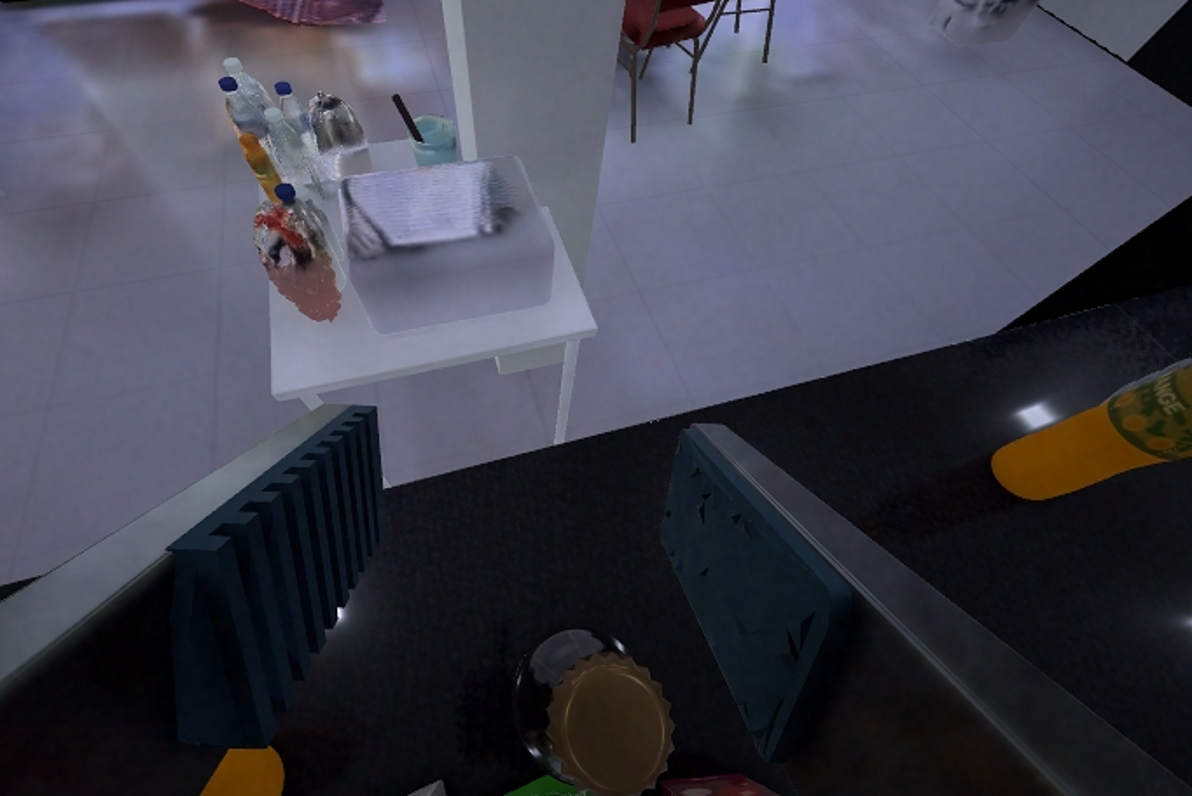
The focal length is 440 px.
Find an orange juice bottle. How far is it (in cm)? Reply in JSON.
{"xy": [1051, 471], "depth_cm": 30.4}
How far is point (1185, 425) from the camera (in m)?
0.24
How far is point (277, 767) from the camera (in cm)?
24.2
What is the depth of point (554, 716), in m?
0.10
